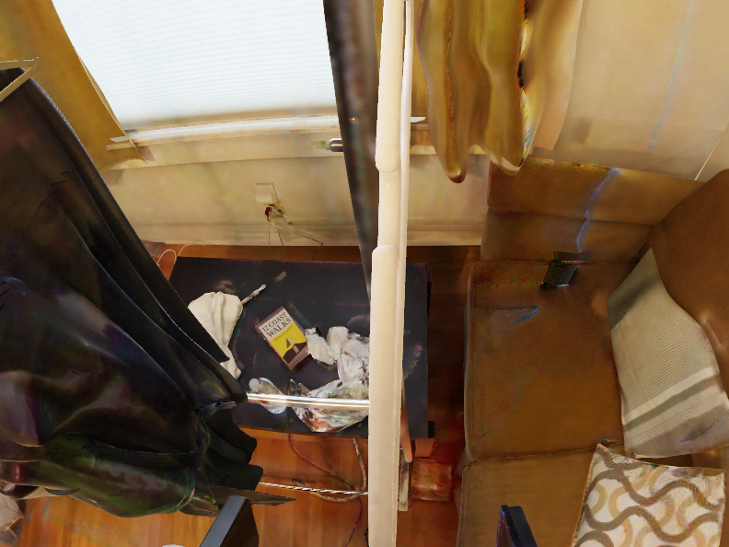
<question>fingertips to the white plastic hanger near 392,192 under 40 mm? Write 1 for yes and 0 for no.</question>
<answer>0</answer>
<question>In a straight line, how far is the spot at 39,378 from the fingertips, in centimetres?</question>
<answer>Approximately 42 cm.</answer>
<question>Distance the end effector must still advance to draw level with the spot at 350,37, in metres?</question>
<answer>Approximately 0.05 m.</answer>
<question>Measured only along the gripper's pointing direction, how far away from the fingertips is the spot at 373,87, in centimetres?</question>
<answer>About 8 cm, forward only.</answer>
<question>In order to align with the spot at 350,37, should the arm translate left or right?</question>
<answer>Pretty sure it's left.</answer>
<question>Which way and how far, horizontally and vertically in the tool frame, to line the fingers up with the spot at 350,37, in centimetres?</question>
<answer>It's 1 cm to the left and 18 cm up in the gripper's frame.</answer>
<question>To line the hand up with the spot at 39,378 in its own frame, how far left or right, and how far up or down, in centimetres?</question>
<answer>The in-plane displacement from the gripper axis to the spot at 39,378 amounts to 37 cm to the left and 6 cm down.</answer>
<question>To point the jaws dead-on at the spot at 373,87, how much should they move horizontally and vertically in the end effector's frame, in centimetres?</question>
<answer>The alignment correction needed for the spot at 373,87 in the gripper's frame is 1 cm to the left and 16 cm up.</answer>
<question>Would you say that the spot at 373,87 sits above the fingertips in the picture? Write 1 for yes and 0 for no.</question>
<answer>1.</answer>
